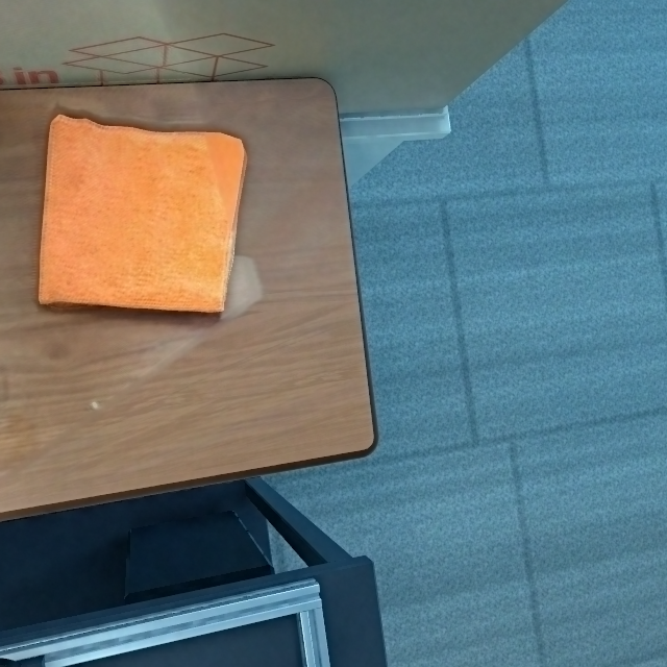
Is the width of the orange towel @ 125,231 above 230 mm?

nope

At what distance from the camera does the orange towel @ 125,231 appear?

554 mm

